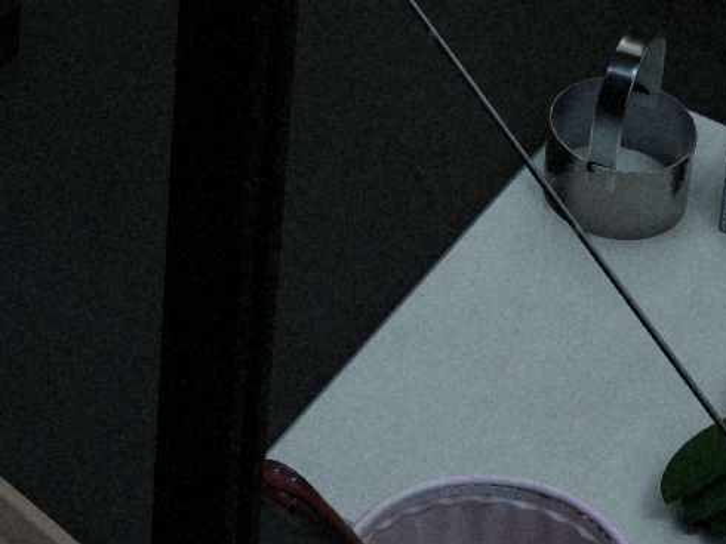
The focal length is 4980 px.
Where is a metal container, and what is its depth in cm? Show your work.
Position in the image: (661, 120)
Endpoints: (606, 238), (637, 26)
Apparent size = sqrt((637 - 606)**2 + (238 - 26)**2) = 214 px
Physical size ~ 8.2 cm
Distance = focal length * physical size / apparent size = 4980 * 8.2 / 214 = 190.8 cm
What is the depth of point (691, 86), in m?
1.970
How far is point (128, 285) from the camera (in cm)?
184.7
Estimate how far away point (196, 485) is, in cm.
119.2
